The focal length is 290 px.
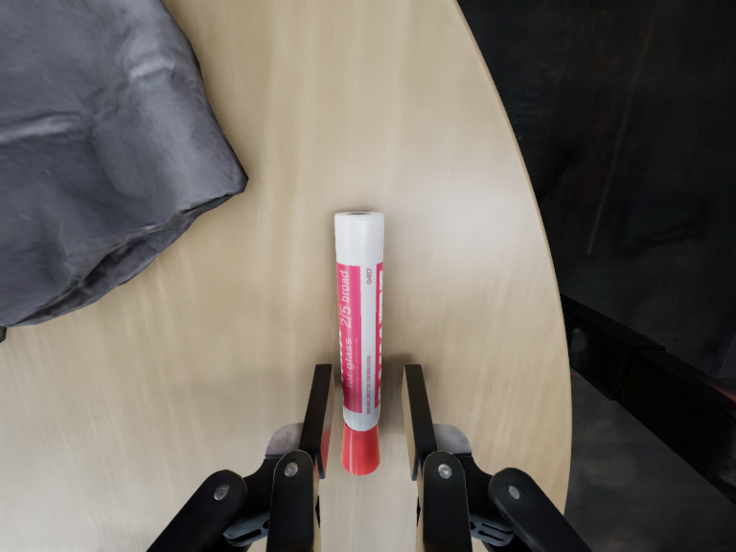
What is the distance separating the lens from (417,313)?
129 mm

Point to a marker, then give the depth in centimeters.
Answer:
(355, 355), 11.4 centimeters

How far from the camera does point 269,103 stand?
105 mm

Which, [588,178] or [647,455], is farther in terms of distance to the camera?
[647,455]

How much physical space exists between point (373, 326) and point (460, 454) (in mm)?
52

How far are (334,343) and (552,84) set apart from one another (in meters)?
0.96

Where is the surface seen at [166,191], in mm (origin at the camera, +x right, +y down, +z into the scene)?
(-73, -31, 105)

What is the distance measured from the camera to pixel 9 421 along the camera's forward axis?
0.14 m

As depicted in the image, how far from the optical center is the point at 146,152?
103 millimetres

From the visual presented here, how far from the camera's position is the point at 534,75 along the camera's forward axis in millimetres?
756

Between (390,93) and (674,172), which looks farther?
(674,172)

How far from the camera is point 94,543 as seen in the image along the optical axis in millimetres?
168

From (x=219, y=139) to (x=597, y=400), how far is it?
1.35 m

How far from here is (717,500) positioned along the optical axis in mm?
1151

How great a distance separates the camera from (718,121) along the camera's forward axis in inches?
30.85

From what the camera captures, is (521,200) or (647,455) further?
(647,455)

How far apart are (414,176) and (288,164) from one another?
48 mm

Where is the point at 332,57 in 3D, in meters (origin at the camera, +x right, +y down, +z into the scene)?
(-0.013, -0.076, 0.101)
